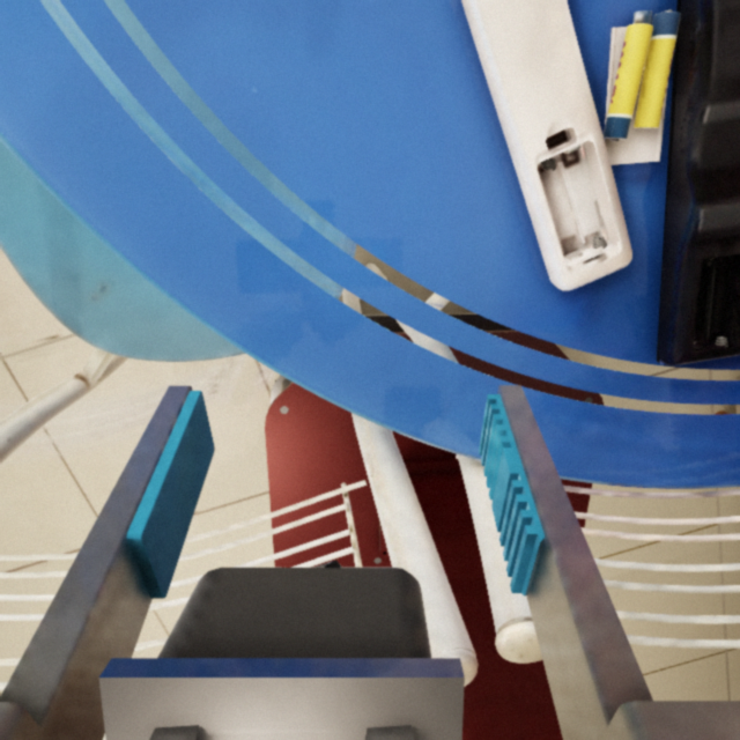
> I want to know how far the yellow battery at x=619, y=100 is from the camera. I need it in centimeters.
Around 23.4 cm.
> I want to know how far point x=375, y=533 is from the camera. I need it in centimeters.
Around 87.8 cm.
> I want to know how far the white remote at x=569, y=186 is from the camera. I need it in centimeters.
Around 24.7 cm.
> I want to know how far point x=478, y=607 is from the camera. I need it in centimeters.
Around 58.2 cm.
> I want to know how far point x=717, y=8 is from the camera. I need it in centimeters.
Around 21.8 cm.
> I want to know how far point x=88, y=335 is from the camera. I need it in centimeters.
Around 57.0 cm.
